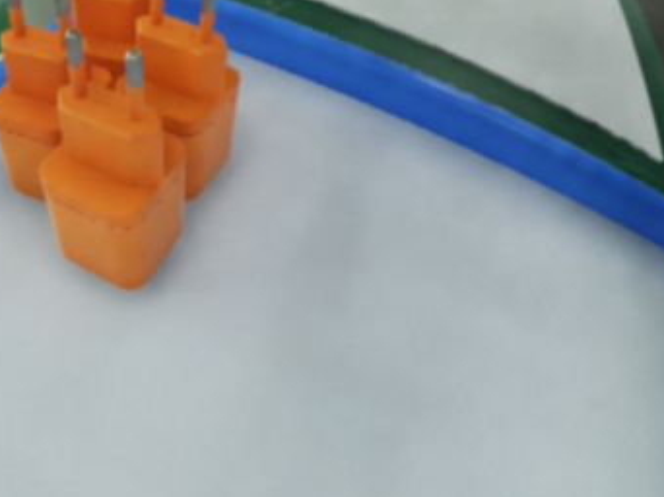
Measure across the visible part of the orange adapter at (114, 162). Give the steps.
Actual size ~ 3.7 cm
Endpoints: (54, 150), (184, 176)
Size in the image = sqrt((184 - 54)**2 + (176 - 150)**2) = 133 px
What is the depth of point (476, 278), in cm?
18.0
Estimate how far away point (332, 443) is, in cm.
13.6
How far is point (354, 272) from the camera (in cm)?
17.4
